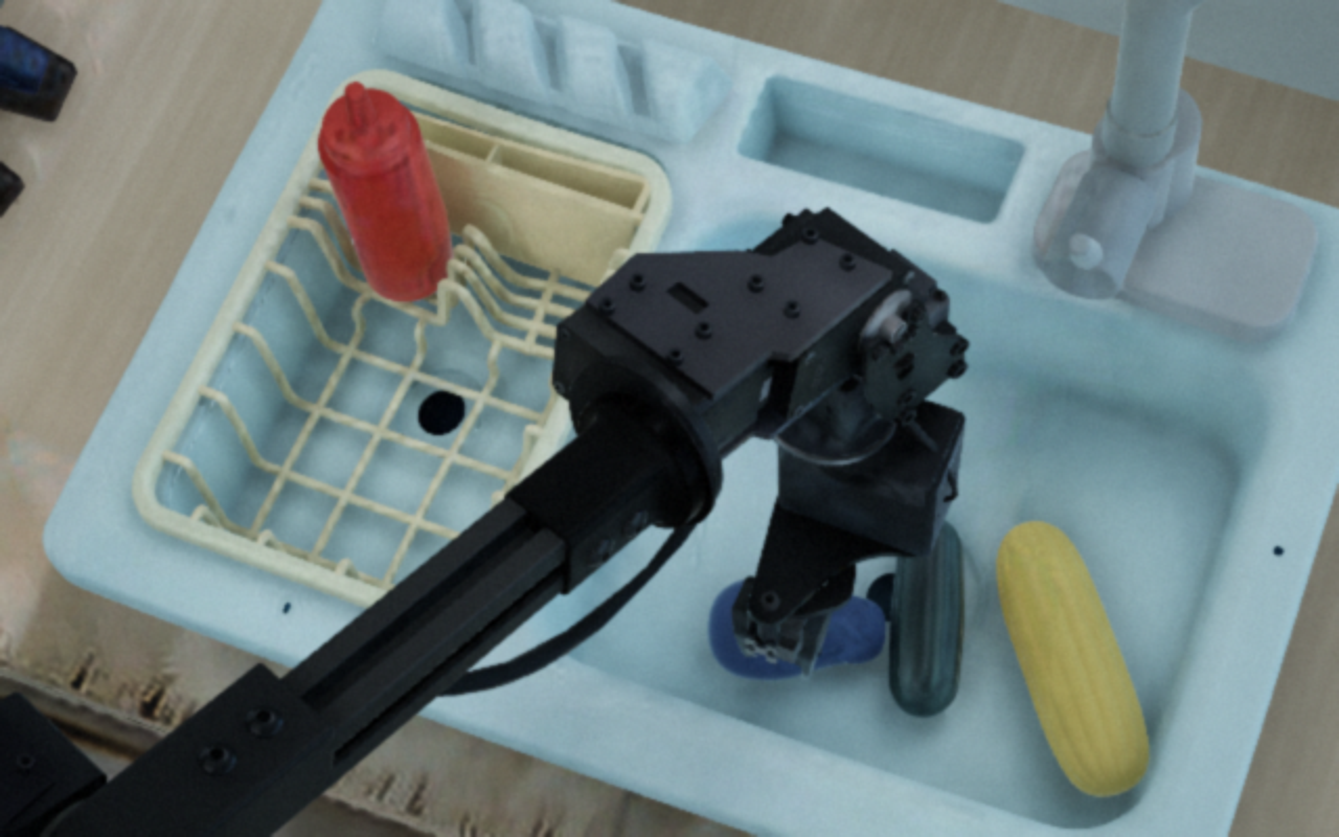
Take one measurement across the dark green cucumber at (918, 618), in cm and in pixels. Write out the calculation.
True size ≈ 2.4 cm
Edges: (891, 618), (964, 618)
Apparent size = 964 − 891 = 73 px
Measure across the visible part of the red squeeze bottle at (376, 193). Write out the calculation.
True size ≈ 3.3 cm
Edges: (339, 206), (434, 174)
Apparent size = √((434 − 339)² + (206 − 174)²) = 100 px
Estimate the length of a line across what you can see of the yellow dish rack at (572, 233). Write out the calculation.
True size ≈ 18.3 cm
Edges: (285, 577), (527, 119)
Apparent size = √((527 − 285)² + (577 − 119)²) = 518 px
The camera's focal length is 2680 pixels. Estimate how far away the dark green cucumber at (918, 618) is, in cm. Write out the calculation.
Depth = focal length × true size / apparent size = 2680 × 2.4 / 73 = 88.1 cm
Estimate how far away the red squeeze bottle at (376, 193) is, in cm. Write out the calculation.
Depth = focal length × true size / apparent size = 2680 × 3.3 / 100 = 88.4 cm
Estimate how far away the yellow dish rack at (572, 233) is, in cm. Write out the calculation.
Depth = focal length × true size / apparent size = 2680 × 18.3 / 518 = 94.7 cm
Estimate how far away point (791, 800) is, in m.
0.828
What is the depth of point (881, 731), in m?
0.892
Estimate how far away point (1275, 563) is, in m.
0.849
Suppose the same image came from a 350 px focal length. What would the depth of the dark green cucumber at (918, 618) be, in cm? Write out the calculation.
Depth = focal length × true size / apparent size = 350 × 2.4 / 73 = 11.5 cm
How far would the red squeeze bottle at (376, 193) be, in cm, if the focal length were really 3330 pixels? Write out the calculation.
Depth = focal length × true size / apparent size = 3330 × 3.3 / 100 = 109.9 cm
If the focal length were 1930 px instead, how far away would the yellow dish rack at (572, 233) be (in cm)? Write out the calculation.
Depth = focal length × true size / apparent size = 1930 × 18.3 / 518 = 68.2 cm
